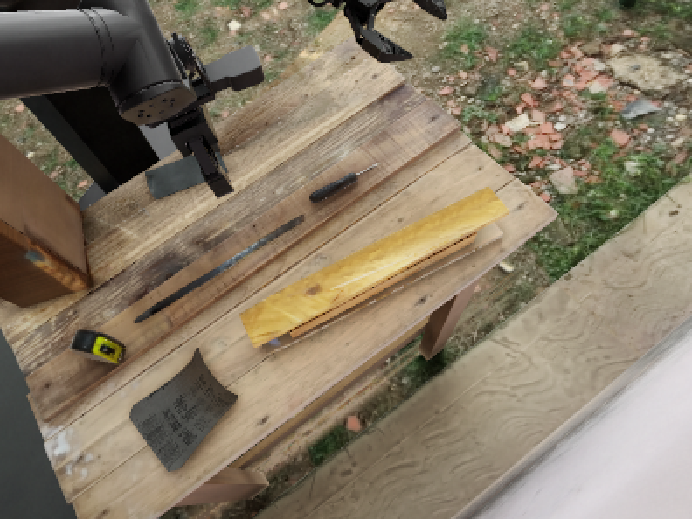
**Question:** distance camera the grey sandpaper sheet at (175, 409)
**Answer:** 788 millimeters

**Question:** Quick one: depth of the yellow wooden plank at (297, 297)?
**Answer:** 793 millimeters

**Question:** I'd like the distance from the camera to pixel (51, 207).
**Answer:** 811 millimeters

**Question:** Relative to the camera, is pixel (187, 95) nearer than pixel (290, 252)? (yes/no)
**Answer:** yes

